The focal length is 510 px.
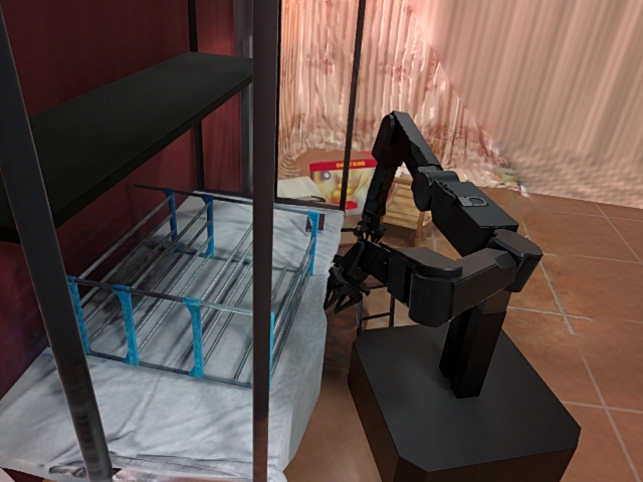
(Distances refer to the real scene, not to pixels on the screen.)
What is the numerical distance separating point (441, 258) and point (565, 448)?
0.94 metres

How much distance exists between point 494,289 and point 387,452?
2.471 feet

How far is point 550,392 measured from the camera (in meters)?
1.70

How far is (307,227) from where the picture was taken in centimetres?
209.0

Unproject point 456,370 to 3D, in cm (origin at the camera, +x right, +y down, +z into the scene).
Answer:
(43.5, 41.5, 163.2)

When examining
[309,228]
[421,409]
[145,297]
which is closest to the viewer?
[145,297]

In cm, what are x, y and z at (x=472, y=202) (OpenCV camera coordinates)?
(40.0, -10.2, 134.1)

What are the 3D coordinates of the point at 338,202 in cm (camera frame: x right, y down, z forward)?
(10.3, -24.0, 314.1)

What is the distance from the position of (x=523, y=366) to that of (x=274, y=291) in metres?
0.92

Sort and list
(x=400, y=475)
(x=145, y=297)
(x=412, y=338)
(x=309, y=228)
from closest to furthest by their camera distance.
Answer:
(x=145, y=297) → (x=400, y=475) → (x=412, y=338) → (x=309, y=228)

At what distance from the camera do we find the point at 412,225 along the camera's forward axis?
2850mm

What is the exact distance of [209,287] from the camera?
1.32 meters

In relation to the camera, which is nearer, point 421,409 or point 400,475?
point 400,475

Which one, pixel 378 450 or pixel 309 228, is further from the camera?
pixel 309 228

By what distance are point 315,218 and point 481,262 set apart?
0.77 m

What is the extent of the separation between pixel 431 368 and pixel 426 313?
3.075 feet

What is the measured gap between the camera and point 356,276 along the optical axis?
3.954ft

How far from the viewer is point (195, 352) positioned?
1307 millimetres

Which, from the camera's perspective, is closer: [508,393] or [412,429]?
[412,429]

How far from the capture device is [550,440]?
1526 mm

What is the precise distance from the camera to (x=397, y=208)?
3063mm

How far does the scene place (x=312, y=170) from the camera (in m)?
2.98

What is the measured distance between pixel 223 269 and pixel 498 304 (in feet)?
2.60
